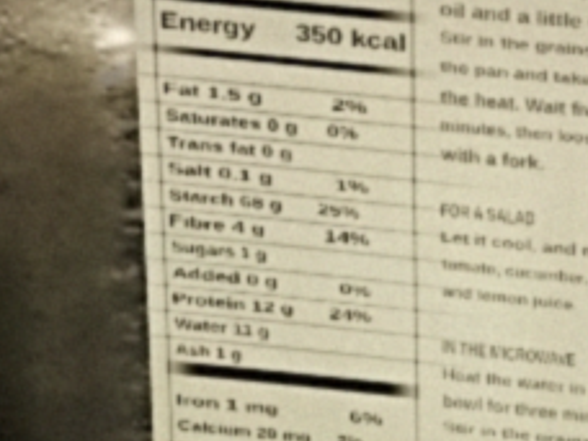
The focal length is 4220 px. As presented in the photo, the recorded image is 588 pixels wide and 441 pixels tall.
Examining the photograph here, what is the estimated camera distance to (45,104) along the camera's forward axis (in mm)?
780

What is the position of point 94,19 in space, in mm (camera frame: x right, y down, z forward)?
(-37, -37, 773)

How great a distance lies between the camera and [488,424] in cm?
72.3

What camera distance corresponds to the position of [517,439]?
0.72 meters

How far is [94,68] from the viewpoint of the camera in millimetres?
775

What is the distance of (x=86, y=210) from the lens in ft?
2.59

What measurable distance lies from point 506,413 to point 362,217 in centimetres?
4.3

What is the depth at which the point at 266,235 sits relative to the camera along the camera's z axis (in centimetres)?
71.8

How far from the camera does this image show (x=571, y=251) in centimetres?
70.4

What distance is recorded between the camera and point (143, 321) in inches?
31.40

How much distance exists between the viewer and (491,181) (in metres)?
0.70

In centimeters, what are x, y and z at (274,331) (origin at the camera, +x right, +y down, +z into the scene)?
(-0.3, 1.9, 72.6)

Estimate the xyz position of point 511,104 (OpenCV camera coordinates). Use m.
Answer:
(0.036, -0.019, 0.693)
